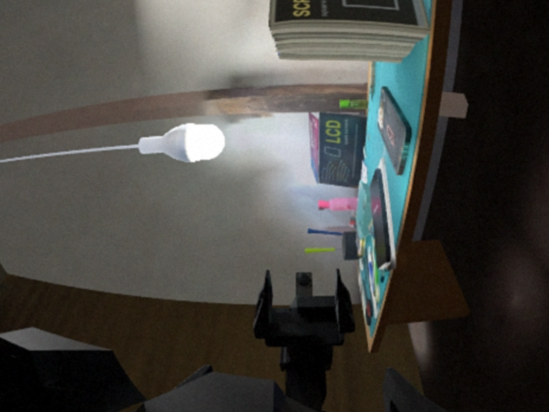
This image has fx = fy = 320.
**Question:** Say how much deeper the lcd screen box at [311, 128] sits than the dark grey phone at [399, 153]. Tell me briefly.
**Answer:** 0.341 m farther.

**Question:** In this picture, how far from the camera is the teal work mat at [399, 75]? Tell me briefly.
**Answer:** 0.379 m from the camera.

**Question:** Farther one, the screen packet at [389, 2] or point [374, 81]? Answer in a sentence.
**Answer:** It's point [374, 81].

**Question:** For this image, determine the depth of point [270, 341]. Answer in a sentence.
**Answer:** I'd estimate 0.382 m.

